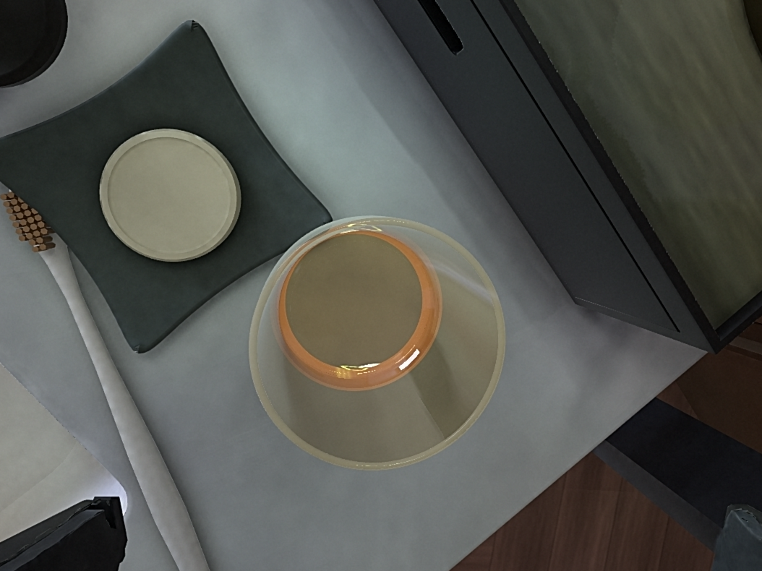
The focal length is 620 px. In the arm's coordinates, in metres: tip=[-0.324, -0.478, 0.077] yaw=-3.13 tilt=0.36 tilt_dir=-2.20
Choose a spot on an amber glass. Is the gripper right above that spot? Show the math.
Amber glass: at (334, 372)
Spot straight below the gripper: (341, 333)
Offset right in the image ≈ -0.003 m
Offset up in the image ≈ -0.014 m
Image right, in the arm's axes = (cos(yaw), sin(yaw)) = (cos(-3.13), sin(-3.13)) = (-1.000, -0.012)
Image up, in the arm's axes = (-sin(yaw), cos(yaw)) = (0.012, -1.000)
Move = offset right × image right + offset up × image up = -0.003 × (-1.000, -0.012) + (-0.014) × (0.012, -1.000) = (0.003, 0.014) m
Target = tip + move = (-0.324, -0.478) + (0.003, 0.014) = (-0.321, -0.464) m
Length of the move = √(0.003² + 0.014²) = 0.014 m
Lined up (within 0.02 m)? 0.014 < 0.02, so yes
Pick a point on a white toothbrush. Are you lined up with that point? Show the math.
White toothbrush: at (174, 518)
Spot straight below the gripper: (341, 333)
Offset right in the image ≈ -0.064 m
Offset up in the image ≈ -0.071 m
Image right, in the arm's axes = (cos(yaw), sin(yaw)) = (cos(-3.13), sin(-3.13)) = (-1.000, -0.012)
Image up, in the arm's axes = (-sin(yaw), cos(yaw)) = (0.012, -1.000)
Move = offset right × image right + offset up × image up = -0.064 × (-1.000, -0.012) + (-0.071) × (0.012, -1.000) = (0.063, 0.072) m
Target = tip + move = (-0.324, -0.478) + (0.063, 0.072) = (-0.261, -0.406) m
Length of the move = √(0.063² + 0.072²) = 0.096 m
Lined up (within 0.02 m)? 0.096 ≥ 0.02, so no
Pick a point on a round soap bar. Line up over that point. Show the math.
Round soap bar: at (150, 178)
Spot straight below the gripper: (341, 333)
Offset right in the image ≈ -0.063 m
Offset up in the image ≈ 0.058 m
Image right, in the arm's axes = (cos(yaw), sin(yaw)) = (cos(-3.13), sin(-3.13)) = (-1.000, -0.012)
Image up, in the arm's axes = (-sin(yaw), cos(yaw)) = (0.012, -1.000)
Move = offset right × image right + offset up × image up = -0.063 × (-1.000, -0.012) + 0.058 × (0.012, -1.000) = (0.064, -0.057) m
Target = tip + move = (-0.324, -0.478) + (0.064, -0.057) = (-0.260, -0.535) m
Length of the move = √(0.064² + (-0.057)²) = 0.086 m
Lined up to begin with (within 0.02 m)? 0.086 ≥ 0.02, so no
